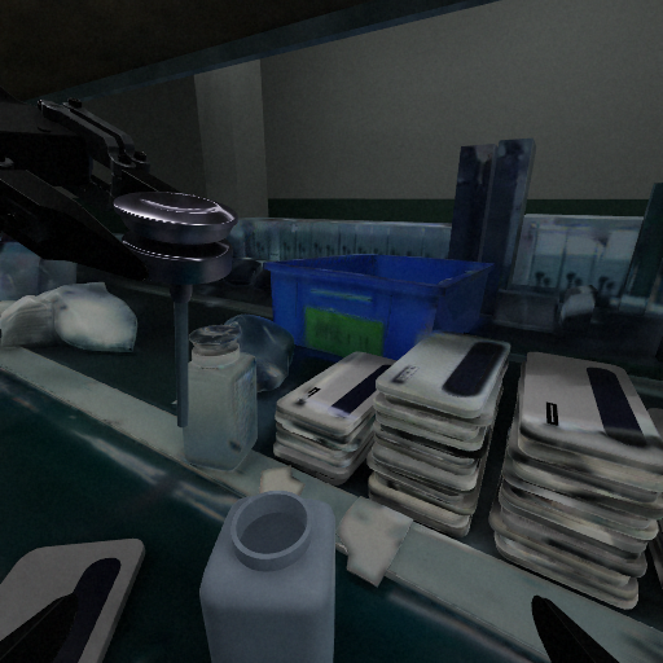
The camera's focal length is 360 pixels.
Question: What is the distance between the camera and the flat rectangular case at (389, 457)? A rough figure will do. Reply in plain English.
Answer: Depth: 27 cm.

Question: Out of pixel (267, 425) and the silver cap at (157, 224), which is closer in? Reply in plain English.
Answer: The silver cap at (157, 224).

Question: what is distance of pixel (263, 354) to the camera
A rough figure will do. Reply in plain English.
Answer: Around 45 cm.

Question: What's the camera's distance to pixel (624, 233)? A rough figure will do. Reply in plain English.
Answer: Around 85 cm.

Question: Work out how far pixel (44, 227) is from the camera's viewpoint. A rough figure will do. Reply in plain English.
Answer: Approximately 12 cm.

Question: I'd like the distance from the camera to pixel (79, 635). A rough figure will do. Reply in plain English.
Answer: Depth: 19 cm.

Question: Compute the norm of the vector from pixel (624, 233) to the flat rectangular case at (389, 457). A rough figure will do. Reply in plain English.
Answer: Roughly 93 cm in a straight line.

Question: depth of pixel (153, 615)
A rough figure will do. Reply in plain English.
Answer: Looks like 21 cm.

